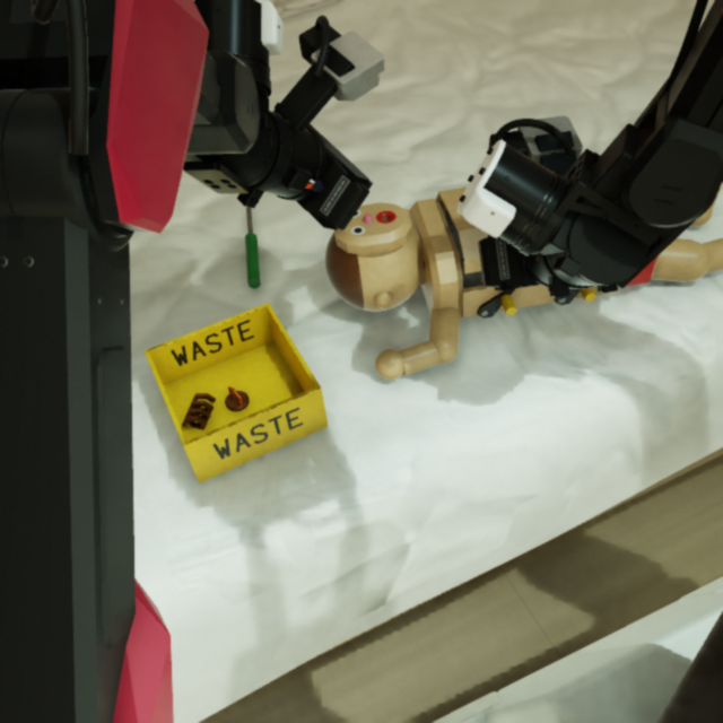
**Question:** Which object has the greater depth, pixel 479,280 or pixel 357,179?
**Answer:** Pixel 479,280.

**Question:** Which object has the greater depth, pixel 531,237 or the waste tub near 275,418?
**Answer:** The waste tub near 275,418.

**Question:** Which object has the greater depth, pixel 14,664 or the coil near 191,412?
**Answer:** The coil near 191,412.

